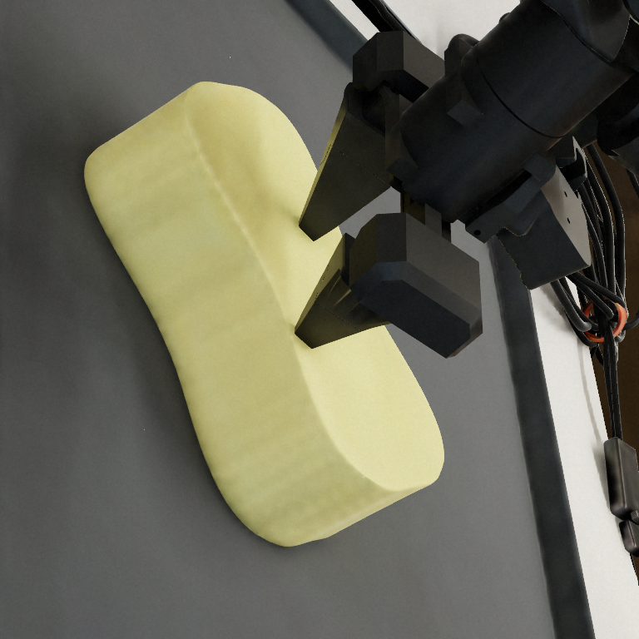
Can you measure the yellow sponge at [332, 410] to the surface at [223, 109]? Use a full sentence.
The distance of the yellow sponge at [332, 410] from the surface at [223, 109] is about 16.7 cm.
depth of the surface at [562, 334] relative to the surface at [531, 194], how much more
Use a full sentence.
From the camera, the surface at [562, 334] is more distant than the surface at [531, 194] by 61.6 cm.
How far does the surface at [610, 88] lie from the point of view of this shot? Use a full sentence.
The image puts the surface at [610, 88] at a depth of 91.2 cm.
